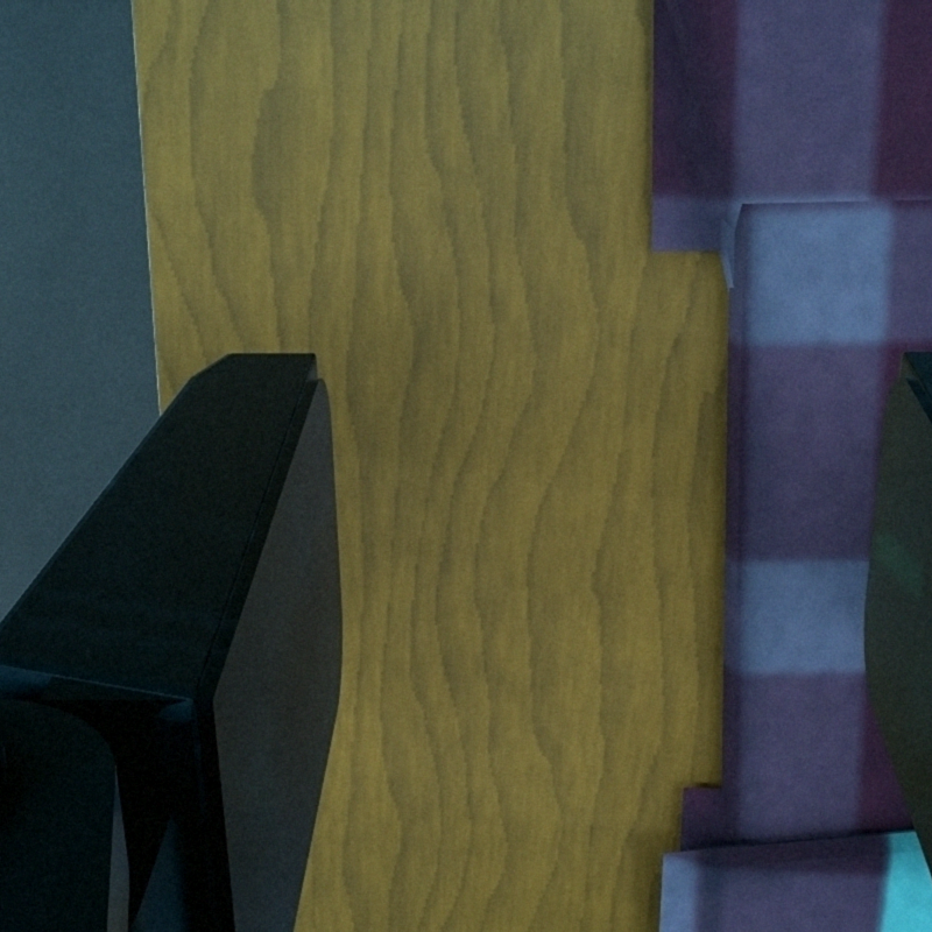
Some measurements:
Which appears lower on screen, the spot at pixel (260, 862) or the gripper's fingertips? the spot at pixel (260, 862)
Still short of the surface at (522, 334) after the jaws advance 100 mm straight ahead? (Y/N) N
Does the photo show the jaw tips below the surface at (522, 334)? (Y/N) Y
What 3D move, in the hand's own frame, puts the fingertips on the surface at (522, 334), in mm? left 6, down 14, forward 73
